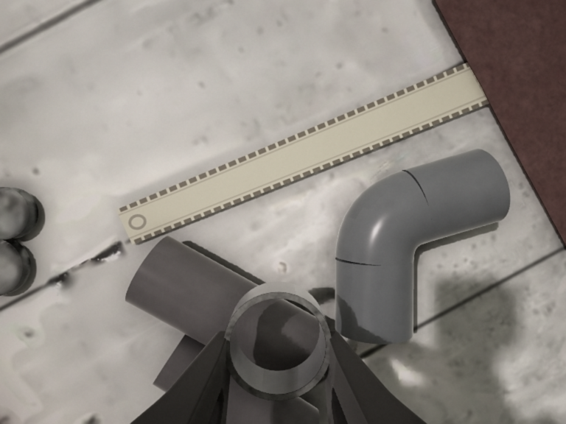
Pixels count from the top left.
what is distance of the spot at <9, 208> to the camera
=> approximately 14.5 cm
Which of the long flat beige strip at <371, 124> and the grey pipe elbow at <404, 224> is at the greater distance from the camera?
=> the long flat beige strip
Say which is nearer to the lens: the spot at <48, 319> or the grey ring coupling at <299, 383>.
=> the grey ring coupling at <299, 383>
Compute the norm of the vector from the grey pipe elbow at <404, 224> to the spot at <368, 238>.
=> approximately 1.3 cm
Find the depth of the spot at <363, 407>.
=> approximately 6.5 cm
